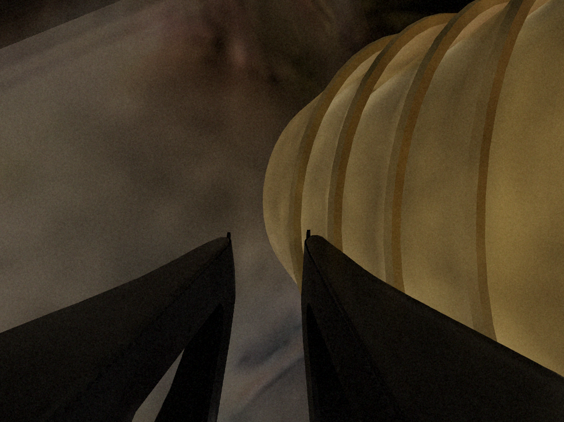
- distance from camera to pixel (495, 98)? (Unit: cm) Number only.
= 5
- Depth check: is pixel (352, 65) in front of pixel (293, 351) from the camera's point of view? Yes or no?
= yes
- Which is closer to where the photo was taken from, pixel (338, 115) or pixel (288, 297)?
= pixel (338, 115)
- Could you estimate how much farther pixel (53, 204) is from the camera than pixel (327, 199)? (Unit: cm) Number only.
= 2
